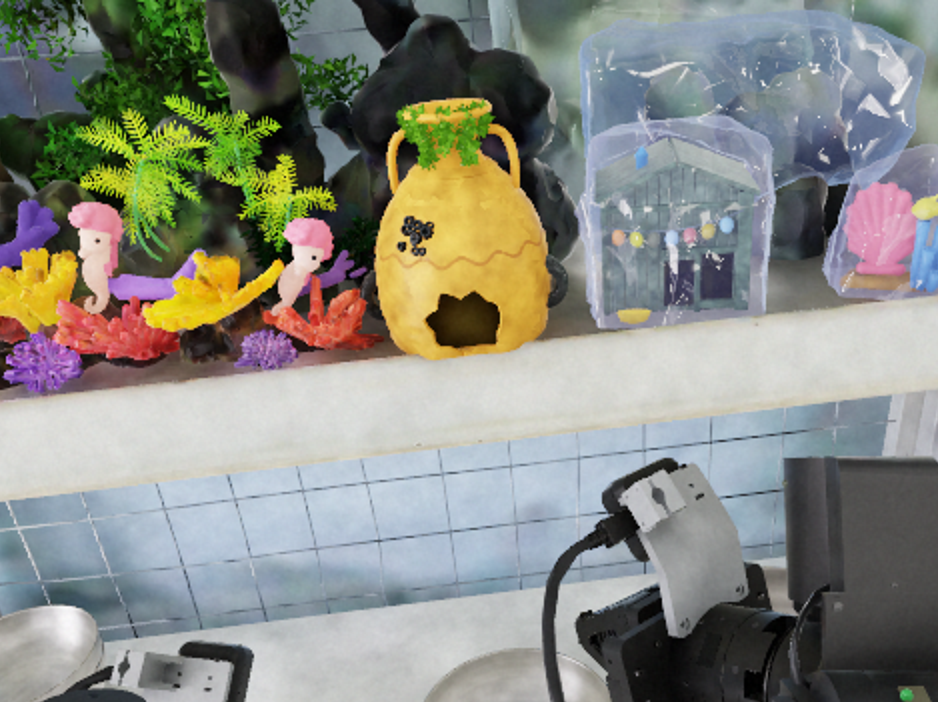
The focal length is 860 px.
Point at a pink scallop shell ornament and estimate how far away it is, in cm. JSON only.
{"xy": [923, 209], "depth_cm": 36.1}
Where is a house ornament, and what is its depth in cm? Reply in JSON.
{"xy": [713, 221], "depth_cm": 35.7}
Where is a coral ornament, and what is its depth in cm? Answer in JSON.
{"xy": [67, 325], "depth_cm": 35.8}
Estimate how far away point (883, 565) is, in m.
0.308
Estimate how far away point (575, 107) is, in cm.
48.6
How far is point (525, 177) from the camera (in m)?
0.420
